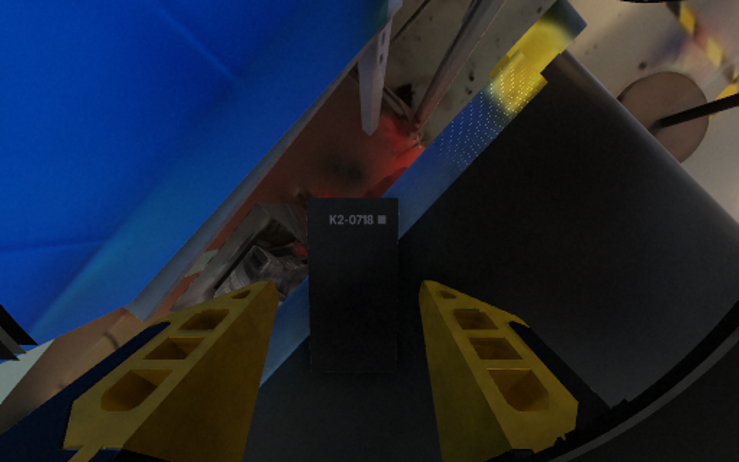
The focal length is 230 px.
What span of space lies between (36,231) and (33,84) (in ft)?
0.348

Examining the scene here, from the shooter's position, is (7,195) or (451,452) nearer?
(451,452)

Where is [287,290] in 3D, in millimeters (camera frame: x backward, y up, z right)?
(-557, -145, -198)

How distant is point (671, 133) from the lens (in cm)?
82.7

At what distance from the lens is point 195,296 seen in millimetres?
626

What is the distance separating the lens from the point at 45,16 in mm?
91

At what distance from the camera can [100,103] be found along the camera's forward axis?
12.5 cm

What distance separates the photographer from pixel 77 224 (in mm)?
168

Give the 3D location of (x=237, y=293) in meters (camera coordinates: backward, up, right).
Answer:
(-0.088, -0.024, -0.051)

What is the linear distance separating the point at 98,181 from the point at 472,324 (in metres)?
0.244

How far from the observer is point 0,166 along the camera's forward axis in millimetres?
114

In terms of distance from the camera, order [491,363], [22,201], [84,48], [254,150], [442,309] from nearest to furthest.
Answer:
[491,363], [442,309], [84,48], [22,201], [254,150]

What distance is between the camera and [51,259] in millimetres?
173

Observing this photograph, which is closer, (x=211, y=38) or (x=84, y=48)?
(x=84, y=48)

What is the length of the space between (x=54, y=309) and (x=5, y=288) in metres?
0.073

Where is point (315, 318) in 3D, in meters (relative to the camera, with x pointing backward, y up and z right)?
(-0.115, -0.044, -0.027)

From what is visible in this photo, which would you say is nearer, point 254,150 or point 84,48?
point 84,48

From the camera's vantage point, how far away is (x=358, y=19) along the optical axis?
0.241 meters

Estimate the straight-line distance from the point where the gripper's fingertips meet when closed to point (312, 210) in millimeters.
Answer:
41

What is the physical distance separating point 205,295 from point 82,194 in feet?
1.983

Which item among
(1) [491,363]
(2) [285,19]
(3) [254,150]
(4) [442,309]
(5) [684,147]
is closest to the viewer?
(1) [491,363]

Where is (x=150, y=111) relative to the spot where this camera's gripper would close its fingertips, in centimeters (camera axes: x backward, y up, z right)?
(-4.5, 10.3, -13.2)

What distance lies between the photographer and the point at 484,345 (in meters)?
0.070

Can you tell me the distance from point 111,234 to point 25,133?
0.118 m

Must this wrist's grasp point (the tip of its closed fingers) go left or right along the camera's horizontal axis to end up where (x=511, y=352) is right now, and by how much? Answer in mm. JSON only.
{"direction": "right", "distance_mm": 49}

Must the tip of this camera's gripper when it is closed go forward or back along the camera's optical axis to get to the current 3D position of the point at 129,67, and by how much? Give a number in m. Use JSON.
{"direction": "forward", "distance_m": 0.019}

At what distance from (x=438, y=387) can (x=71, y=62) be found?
8.32 inches
